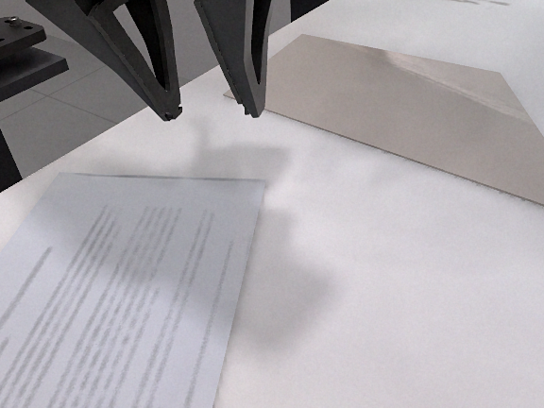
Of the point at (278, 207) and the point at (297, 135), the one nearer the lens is the point at (278, 207).
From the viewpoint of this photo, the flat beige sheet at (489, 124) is 388 millimetres away.
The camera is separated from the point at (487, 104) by 410 millimetres.
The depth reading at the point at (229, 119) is 421 millimetres.
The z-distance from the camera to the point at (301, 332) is 259 millimetres.
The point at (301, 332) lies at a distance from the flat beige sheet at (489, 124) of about 227 millimetres.
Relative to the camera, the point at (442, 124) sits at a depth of 392 millimetres.
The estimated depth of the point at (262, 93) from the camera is 238 millimetres.
